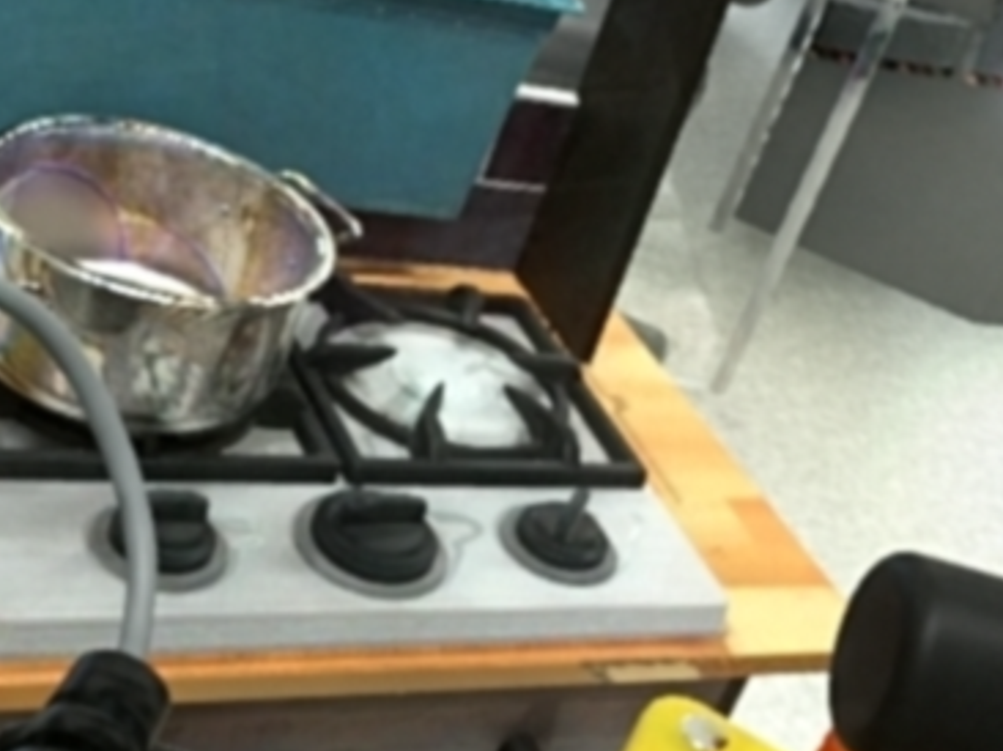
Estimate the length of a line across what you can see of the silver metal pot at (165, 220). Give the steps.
Real size: about 13.3 cm
Opposite edges: (0, 129), (284, 361)
Size in pixels = sqrt((284 - 0)^2 + (361 - 129)^2) = 367 px
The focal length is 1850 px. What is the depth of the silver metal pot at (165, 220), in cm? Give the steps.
Depth = focal length * real size / size in pixels = 1850 * 13.3 / 367 = 67.0 cm
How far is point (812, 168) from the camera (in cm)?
201.9
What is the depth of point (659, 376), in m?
0.896
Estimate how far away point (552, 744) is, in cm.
73.0
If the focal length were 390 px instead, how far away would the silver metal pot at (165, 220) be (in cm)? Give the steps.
Depth = focal length * real size / size in pixels = 390 * 13.3 / 367 = 14.1 cm
